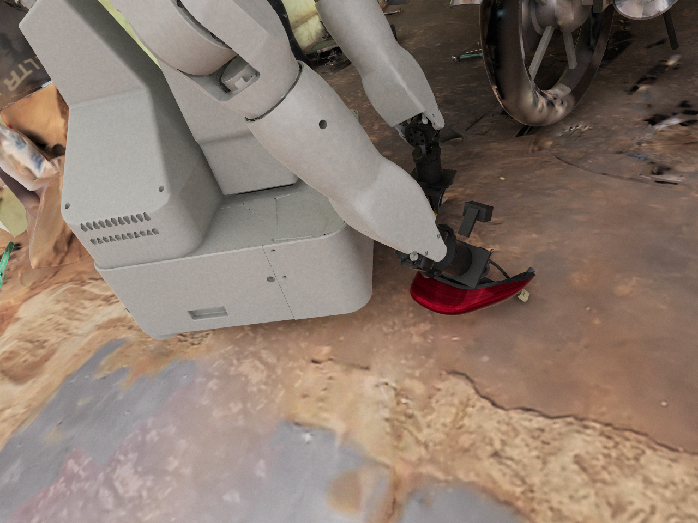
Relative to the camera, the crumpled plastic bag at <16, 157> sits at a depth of 1291 mm.
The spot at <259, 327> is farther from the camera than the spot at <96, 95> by 176 mm.
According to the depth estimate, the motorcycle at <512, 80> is 1145 mm from the camera.
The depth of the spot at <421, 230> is 682 mm.
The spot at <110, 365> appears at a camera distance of 1091 mm.
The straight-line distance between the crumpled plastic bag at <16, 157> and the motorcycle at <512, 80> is 1266 mm.
